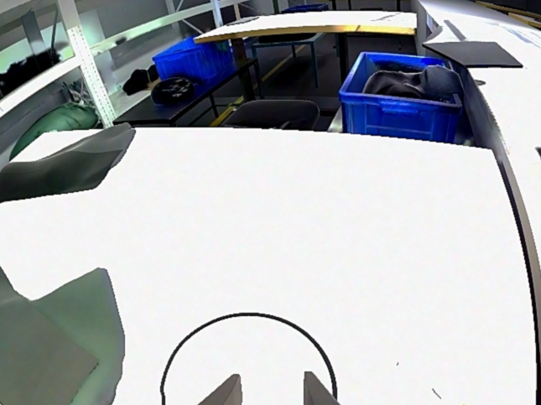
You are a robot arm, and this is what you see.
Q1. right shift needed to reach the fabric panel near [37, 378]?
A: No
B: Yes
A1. A

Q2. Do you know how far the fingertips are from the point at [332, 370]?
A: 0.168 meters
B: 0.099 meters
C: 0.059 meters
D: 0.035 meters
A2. B

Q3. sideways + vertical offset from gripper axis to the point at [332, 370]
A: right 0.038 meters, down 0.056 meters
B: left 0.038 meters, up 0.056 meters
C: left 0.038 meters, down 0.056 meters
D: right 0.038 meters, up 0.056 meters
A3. A

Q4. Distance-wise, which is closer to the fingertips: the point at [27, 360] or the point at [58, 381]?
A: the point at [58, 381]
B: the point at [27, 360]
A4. A

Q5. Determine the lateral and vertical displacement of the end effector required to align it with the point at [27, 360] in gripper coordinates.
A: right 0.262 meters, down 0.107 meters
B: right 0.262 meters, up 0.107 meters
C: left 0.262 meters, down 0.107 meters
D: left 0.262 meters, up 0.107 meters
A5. C

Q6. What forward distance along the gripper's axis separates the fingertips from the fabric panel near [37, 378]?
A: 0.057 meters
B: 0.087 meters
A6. A

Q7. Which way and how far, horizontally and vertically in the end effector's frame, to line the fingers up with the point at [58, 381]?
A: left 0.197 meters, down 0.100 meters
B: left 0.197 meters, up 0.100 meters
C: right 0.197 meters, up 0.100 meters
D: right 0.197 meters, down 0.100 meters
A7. A

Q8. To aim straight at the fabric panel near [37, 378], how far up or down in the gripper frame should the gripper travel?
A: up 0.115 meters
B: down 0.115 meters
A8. B

